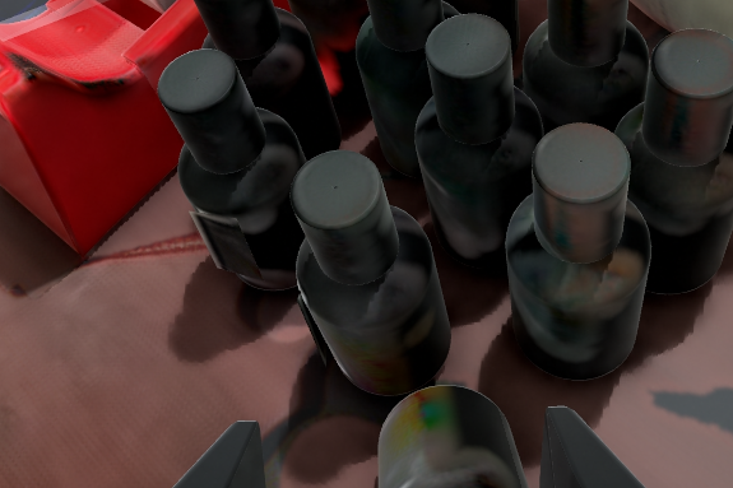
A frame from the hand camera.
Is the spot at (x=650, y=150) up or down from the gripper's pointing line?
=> down
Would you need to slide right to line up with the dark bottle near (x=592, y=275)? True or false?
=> true
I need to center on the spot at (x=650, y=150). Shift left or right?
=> right
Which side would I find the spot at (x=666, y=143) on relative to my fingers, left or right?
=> right
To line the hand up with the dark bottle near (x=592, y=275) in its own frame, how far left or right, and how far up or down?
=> right 4.4 cm / down 3.4 cm
